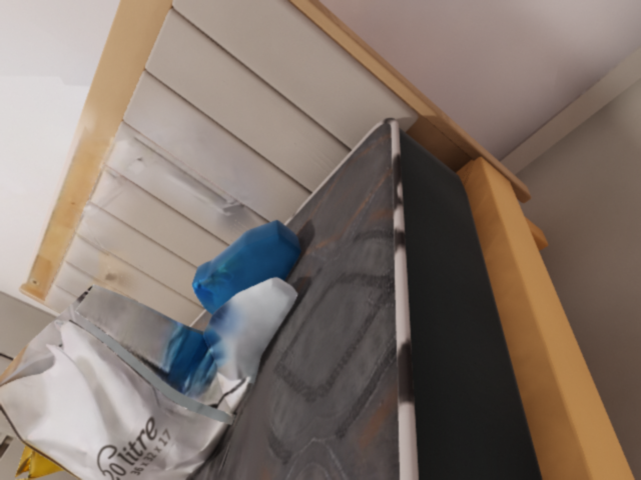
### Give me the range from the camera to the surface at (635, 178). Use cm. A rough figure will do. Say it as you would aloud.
ninety-three centimetres

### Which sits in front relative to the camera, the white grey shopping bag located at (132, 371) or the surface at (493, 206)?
the white grey shopping bag located at (132, 371)

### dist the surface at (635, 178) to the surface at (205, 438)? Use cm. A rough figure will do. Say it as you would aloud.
one hundred three centimetres

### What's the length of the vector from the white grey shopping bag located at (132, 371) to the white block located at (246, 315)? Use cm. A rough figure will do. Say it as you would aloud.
twenty centimetres

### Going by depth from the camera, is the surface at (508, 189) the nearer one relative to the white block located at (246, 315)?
no

